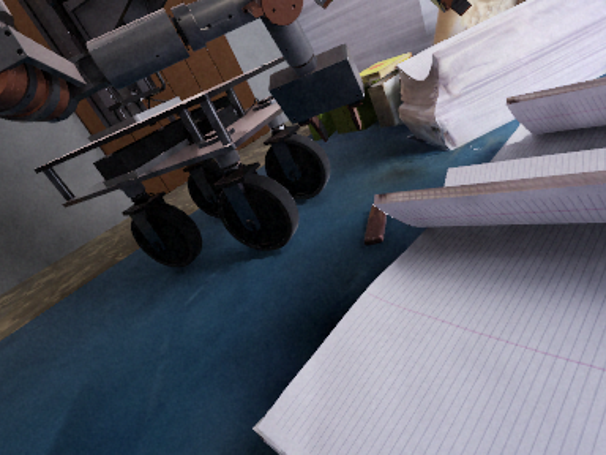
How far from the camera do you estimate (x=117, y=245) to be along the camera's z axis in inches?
62.28

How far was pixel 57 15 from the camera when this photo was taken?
0.85 metres

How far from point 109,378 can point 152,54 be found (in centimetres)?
60.4

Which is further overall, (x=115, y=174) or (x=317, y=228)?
(x=317, y=228)

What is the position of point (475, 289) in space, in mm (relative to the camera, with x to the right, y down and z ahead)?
(192, 69, 395)

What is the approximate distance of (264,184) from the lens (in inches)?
32.02

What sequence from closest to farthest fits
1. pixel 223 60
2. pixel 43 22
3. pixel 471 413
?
pixel 471 413 < pixel 43 22 < pixel 223 60

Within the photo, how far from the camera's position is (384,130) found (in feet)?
4.60

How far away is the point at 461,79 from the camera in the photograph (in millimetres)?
938

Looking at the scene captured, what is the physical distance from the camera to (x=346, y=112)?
1.54m

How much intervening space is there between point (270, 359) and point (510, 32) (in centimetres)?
96.4

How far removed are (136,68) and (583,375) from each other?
556 millimetres

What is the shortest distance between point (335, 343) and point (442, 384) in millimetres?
128

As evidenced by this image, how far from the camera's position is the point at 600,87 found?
482 mm

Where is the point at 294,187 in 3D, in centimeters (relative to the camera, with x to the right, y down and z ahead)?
(-2.1, -11.7, 109.5)

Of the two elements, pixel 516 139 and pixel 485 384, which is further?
pixel 516 139

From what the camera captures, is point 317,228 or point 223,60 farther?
point 223,60

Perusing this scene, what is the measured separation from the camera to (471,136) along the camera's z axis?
0.98m

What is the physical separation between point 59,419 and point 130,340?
0.587 feet

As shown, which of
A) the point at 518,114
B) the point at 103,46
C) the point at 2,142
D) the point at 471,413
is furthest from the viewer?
the point at 2,142

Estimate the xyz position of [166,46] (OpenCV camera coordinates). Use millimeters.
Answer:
(-162, -217, 469)

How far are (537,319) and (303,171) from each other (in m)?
0.79

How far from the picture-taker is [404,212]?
1.538 ft
